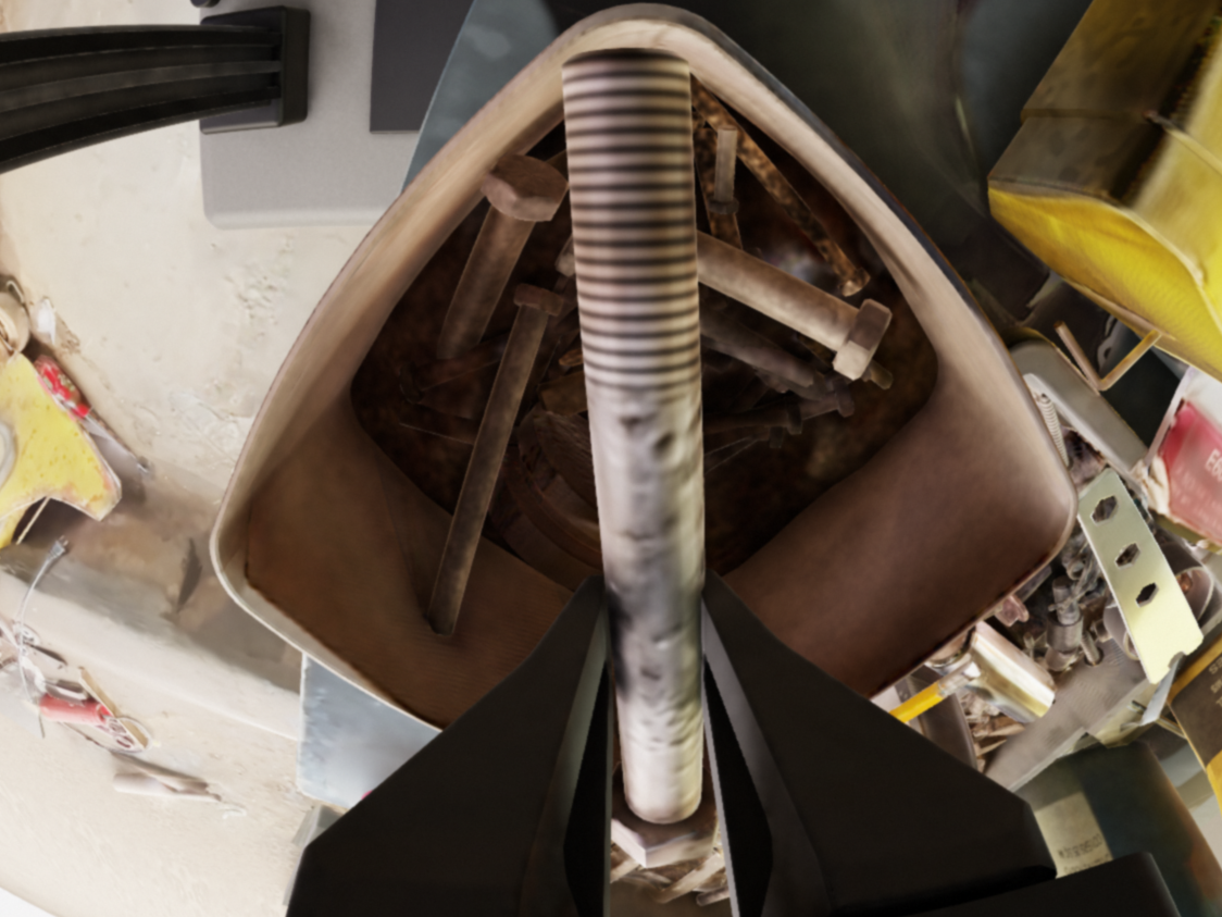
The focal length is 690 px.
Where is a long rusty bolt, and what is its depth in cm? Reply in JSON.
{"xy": [661, 519], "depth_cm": 9.3}
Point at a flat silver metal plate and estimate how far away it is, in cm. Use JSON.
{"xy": [1174, 619], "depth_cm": 24.2}
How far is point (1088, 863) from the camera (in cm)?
31.5
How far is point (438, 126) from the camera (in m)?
0.165
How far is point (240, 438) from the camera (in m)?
1.216
